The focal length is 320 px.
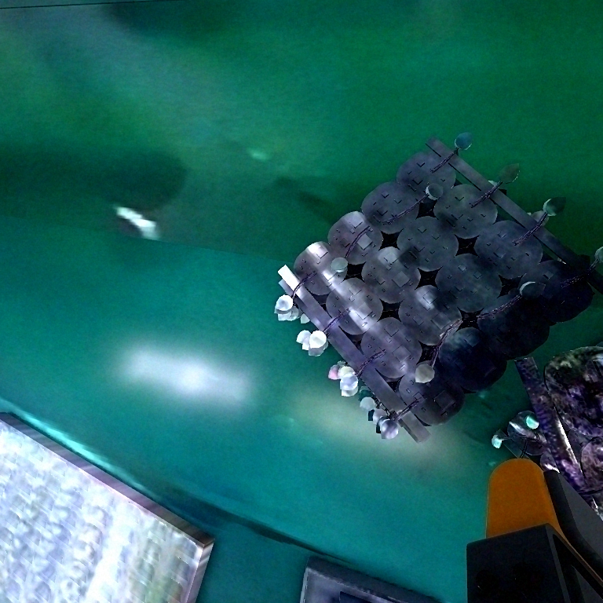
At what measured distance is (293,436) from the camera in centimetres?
24.7

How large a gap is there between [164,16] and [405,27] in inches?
10.28

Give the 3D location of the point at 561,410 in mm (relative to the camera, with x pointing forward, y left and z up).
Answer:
(101, -82, -34)

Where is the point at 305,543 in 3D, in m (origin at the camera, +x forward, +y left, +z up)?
(0.233, -0.003, -0.177)

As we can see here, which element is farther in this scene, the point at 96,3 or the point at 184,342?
the point at 96,3

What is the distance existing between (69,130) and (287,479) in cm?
42.1

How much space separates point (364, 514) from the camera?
0.228 m

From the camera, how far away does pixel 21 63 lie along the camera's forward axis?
0.387 meters

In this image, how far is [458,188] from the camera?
15.6 centimetres

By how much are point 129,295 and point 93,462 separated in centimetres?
15.0

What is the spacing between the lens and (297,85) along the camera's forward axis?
30.0 centimetres

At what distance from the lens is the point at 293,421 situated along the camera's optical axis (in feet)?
0.818

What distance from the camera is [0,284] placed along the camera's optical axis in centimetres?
33.5

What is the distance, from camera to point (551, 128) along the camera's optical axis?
246mm

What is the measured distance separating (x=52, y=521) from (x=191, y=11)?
0.509 metres

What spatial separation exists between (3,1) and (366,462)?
2.258 ft

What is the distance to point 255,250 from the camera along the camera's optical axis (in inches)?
11.09

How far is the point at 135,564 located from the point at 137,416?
0.355ft

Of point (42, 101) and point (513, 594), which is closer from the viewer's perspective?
point (513, 594)

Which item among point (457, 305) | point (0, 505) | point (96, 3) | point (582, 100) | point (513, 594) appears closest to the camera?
point (513, 594)

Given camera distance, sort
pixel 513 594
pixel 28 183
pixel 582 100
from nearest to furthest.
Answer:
1. pixel 513 594
2. pixel 582 100
3. pixel 28 183

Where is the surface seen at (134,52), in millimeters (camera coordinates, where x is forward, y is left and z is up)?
(351, 184, 274)
